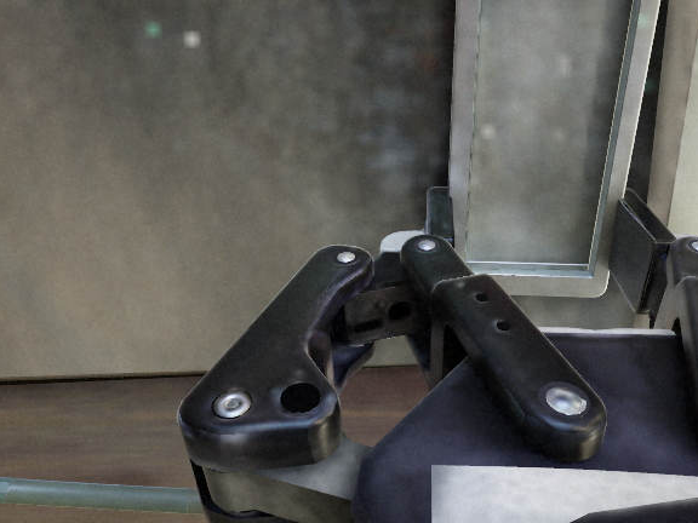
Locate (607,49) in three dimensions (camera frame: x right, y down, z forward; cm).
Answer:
(6.8, -5.6, 13.4)

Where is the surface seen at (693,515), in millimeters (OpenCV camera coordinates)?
(26, 19, 38)

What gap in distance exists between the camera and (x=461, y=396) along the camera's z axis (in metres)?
0.083

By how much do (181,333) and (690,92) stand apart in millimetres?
186

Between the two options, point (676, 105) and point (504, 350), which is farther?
point (676, 105)

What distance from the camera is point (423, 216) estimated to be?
0.174 m

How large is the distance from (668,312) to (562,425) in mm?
52

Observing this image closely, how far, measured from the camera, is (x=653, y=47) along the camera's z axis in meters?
0.142

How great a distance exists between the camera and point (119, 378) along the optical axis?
0.240m

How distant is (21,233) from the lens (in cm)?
19.9

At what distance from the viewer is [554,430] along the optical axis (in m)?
0.068

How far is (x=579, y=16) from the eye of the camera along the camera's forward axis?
0.132 meters

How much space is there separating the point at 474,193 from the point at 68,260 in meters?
0.147

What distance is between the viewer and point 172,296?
0.201 meters

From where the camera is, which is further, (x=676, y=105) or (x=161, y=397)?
(x=161, y=397)

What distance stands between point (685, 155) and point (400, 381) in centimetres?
13.4

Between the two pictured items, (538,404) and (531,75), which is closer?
(538,404)
